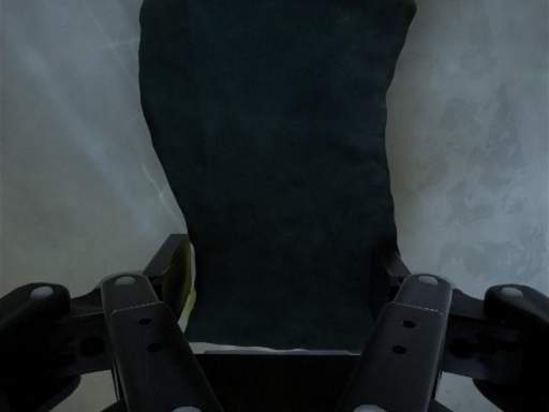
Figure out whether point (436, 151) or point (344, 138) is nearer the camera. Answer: point (344, 138)
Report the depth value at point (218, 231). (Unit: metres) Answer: 0.13 m
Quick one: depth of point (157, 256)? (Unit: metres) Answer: 0.13 m
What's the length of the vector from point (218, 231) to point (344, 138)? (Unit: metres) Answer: 0.05 m
